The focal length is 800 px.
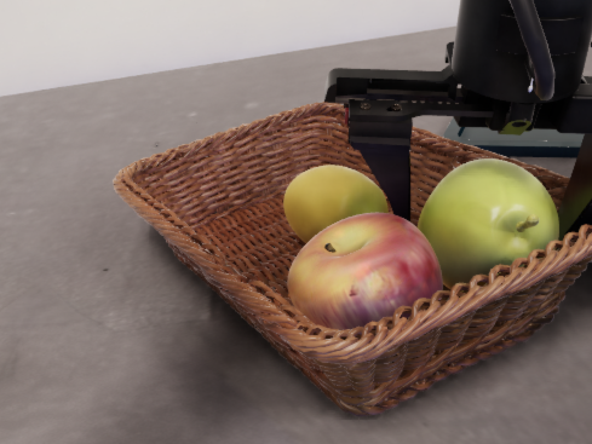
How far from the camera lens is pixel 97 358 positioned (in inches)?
18.45

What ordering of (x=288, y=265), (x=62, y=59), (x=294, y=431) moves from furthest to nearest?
(x=62, y=59)
(x=288, y=265)
(x=294, y=431)

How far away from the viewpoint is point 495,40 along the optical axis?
0.349m

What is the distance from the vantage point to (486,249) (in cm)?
39.7

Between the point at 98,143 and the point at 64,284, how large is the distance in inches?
11.44

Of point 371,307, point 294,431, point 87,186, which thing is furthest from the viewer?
point 87,186

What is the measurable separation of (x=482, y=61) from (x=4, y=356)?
328 millimetres

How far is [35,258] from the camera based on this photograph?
595 mm

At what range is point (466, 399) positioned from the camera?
40.3 centimetres

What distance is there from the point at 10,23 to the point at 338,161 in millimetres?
605

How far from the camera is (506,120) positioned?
0.373 m

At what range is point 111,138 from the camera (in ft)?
2.685

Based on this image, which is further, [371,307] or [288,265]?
[288,265]

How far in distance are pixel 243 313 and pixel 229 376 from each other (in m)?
0.046

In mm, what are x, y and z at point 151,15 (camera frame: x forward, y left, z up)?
(1002, 186, 268)

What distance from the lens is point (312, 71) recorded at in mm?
927

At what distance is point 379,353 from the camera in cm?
34.5

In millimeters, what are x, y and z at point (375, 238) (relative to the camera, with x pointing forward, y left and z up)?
(385, -37, -8)

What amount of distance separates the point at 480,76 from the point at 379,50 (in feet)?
2.040

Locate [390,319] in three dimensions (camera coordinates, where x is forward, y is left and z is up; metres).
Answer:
(0.357, -0.040, -0.042)

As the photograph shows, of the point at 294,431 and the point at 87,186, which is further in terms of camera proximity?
the point at 87,186

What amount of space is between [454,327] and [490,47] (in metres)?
0.130

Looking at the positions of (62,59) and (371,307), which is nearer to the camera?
(371,307)
